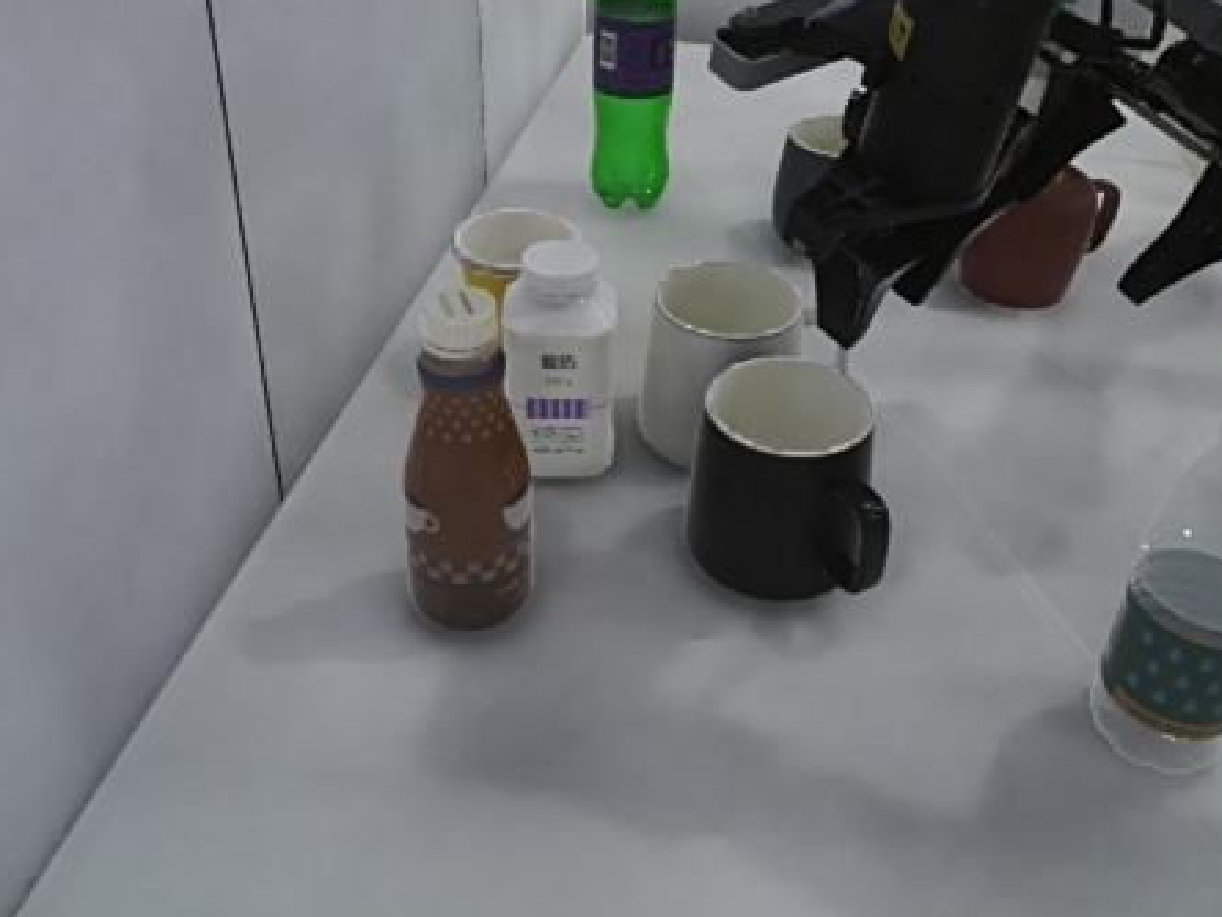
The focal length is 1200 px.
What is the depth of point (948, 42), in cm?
43.9
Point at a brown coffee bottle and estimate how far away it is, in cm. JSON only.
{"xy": [466, 436], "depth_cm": 50.7}
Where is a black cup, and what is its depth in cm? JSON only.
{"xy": [810, 519], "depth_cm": 56.0}
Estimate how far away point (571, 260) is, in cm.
61.5
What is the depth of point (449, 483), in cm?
51.2
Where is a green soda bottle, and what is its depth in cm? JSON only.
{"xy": [650, 31], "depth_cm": 85.7}
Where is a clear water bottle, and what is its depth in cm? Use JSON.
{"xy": [1201, 593], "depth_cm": 46.1}
